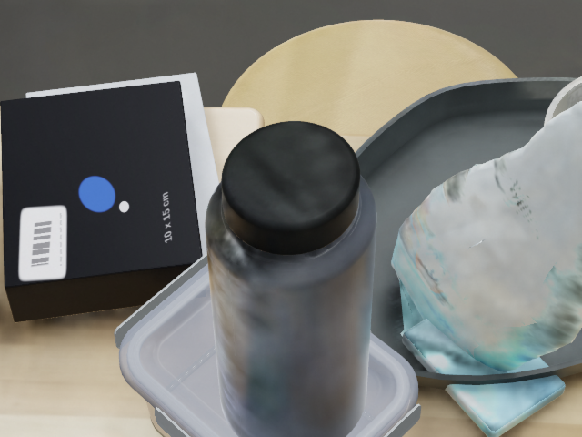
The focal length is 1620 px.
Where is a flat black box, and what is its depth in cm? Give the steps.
Location: (66, 193)
Opposite edges: (2, 212), (194, 188)
Span in the image = √((194 − 2)² + (212 − 188)²) = 193 px
True span ≈ 12.5 cm
Distance = focal length × true span ÷ span in the image = 1620 × 12.5 ÷ 193 = 104.9 cm
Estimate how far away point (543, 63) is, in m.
2.472
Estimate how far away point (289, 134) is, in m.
0.792
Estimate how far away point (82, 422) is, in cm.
101.2
